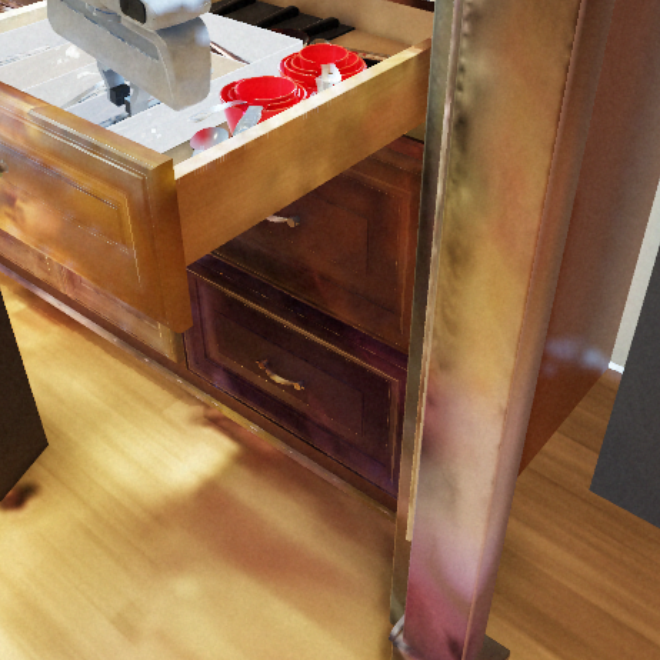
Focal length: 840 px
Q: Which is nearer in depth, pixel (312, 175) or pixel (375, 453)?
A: pixel (312, 175)
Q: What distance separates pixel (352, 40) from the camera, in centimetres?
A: 107.1
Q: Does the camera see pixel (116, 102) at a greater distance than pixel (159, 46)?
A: yes
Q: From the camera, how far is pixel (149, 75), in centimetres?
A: 74.1
